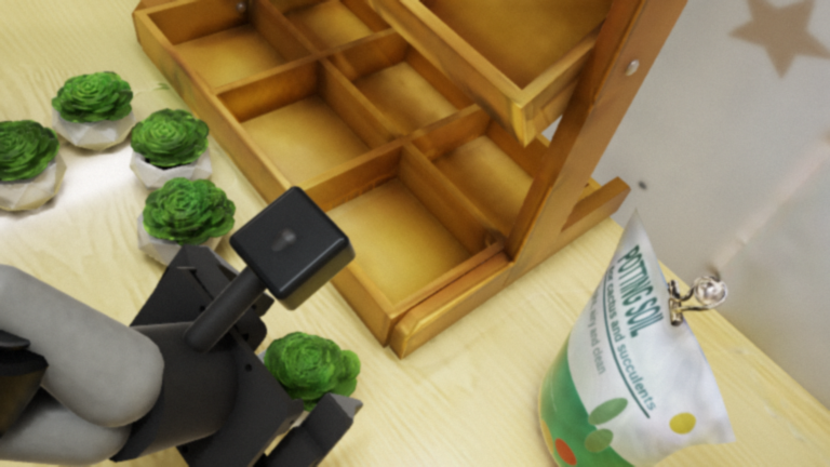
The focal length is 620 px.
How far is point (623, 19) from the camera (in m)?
0.320
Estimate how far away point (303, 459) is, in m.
0.304
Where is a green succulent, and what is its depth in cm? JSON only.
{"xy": [209, 222], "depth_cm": 46.8}
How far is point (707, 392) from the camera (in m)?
0.317
